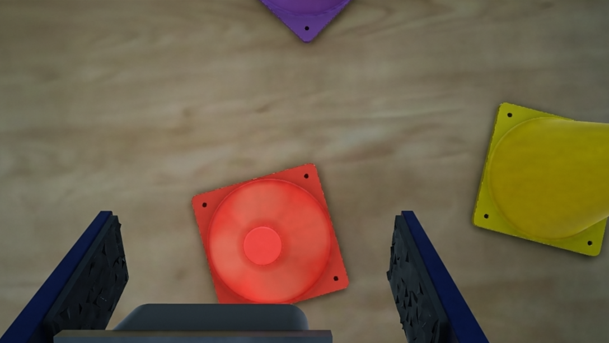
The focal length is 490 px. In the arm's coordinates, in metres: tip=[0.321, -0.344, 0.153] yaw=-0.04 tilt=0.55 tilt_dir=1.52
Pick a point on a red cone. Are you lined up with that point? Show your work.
Red cone: at (267, 223)
Going straight down, the gripper lands at: (270, 240)
Error right in the image ≈ -0.002 m
Error up in the image ≈ 0.011 m
Image right, in the arm's axes = (cos(yaw), sin(yaw)) = (cos(-0.04), sin(-0.04)) = (0.999, -0.040)
Image up, in the arm's axes = (-sin(yaw), cos(yaw)) = (0.040, 0.999)
Move = error right × image right + error up × image up = -0.002 × (0.999, -0.040) + 0.011 × (0.040, 0.999) = (-0.002, 0.011) m
Target = tip + move = (0.321, -0.344) + (-0.002, 0.011) = (0.319, -0.333) m
Distance to move = √((-0.002)² + 0.011²) = 0.011 m
Lined up (within 0.02 m)? 0.011 < 0.02, so yes
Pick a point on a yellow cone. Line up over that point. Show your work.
Yellow cone: at (570, 195)
Going straight down, the gripper lands at: (270, 240)
Error right in the image ≈ 0.246 m
Error up in the image ≈ 0.035 m
Image right, in the arm's axes = (cos(yaw), sin(yaw)) = (cos(-0.04), sin(-0.04)) = (0.999, -0.040)
Image up, in the arm's axes = (-sin(yaw), cos(yaw)) = (0.040, 0.999)
Move = error right × image right + error up × image up = 0.246 × (0.999, -0.040) + 0.035 × (0.040, 0.999) = (0.247, 0.025) m
Target = tip + move = (0.321, -0.344) + (0.247, 0.025) = (0.568, -0.319) m
Distance to move = √(0.247² + 0.025²) = 0.248 m
Lined up already (within 0.02 m)? 0.248 ≥ 0.02, so no
